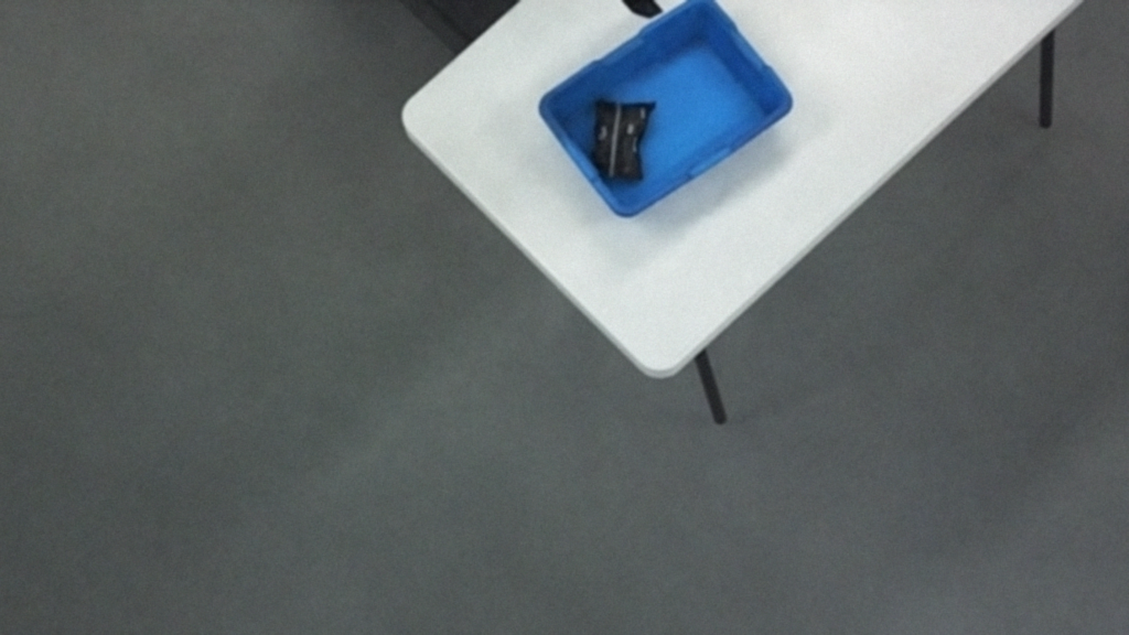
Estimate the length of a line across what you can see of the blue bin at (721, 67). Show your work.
Actual span ≈ 32.0 cm
Opposite edges: (577, 166), (750, 46)
Apparent span = √((750 - 577)² + (166 - 46)²) = 211 px
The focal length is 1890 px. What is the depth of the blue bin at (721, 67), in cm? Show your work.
Depth = focal length × actual span / apparent span = 1890 × 32.0 / 211 = 286.6 cm
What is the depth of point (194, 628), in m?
3.445
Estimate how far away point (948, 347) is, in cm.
351.7
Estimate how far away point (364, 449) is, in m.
3.534
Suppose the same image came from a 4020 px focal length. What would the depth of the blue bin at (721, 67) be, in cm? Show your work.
Depth = focal length × actual span / apparent span = 4020 × 32.0 / 211 = 609.7 cm
